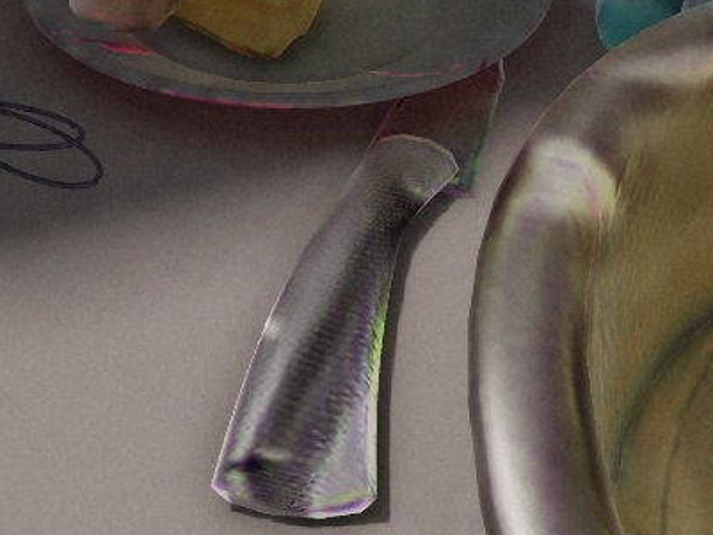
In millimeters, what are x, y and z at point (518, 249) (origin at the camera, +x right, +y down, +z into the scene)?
(19, -2, 84)

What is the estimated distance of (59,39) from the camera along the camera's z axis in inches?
10.07

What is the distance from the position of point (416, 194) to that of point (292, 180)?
0.042 m

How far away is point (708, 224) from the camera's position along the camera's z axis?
0.141 m

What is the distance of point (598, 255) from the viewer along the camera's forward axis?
10.2cm

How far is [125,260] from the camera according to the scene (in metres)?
0.200

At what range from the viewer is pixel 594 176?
0.319 ft

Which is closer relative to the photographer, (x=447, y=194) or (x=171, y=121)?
(x=447, y=194)

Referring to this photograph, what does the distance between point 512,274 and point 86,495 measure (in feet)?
0.362

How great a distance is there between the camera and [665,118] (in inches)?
4.52

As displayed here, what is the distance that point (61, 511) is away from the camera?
14.7 centimetres

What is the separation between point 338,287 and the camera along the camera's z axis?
0.176 meters

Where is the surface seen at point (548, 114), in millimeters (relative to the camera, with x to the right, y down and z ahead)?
(28, -22, 104)

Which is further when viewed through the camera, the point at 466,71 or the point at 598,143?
the point at 466,71

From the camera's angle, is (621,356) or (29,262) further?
(29,262)

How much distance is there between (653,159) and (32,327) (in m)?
0.148

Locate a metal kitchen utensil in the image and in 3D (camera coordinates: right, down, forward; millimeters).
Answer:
(324, 372), at (-7, 23, 156)

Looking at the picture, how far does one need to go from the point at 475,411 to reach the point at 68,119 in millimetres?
213
